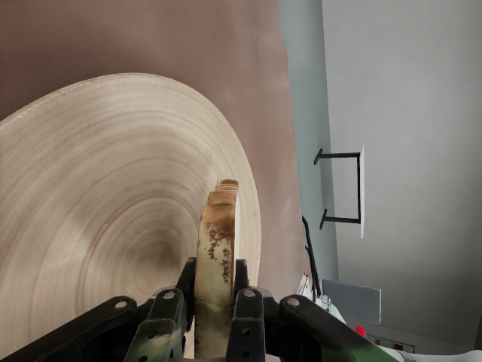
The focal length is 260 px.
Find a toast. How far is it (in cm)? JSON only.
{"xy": [214, 311], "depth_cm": 11.5}
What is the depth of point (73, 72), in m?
0.172
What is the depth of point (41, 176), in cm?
12.8
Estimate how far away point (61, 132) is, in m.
0.130
